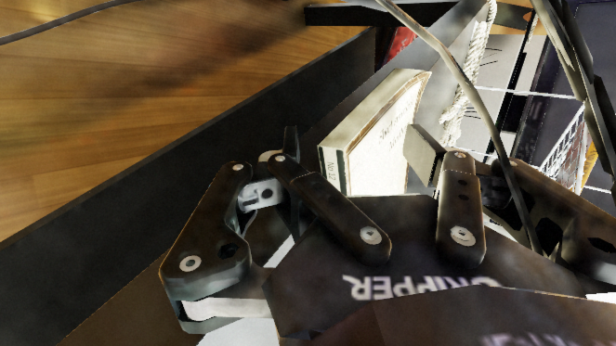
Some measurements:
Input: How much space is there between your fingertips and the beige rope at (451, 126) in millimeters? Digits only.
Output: 369
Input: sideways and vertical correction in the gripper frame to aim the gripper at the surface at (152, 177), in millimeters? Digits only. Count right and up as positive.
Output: [-206, -102]
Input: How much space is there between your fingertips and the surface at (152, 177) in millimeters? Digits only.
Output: 250
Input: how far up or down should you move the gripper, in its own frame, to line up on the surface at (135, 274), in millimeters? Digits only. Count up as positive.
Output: -216
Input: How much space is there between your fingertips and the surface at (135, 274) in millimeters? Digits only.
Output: 325
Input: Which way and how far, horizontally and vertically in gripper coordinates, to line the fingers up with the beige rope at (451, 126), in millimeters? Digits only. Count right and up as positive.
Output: [234, -110]
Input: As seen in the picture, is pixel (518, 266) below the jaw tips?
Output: yes
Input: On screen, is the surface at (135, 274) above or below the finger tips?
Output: below
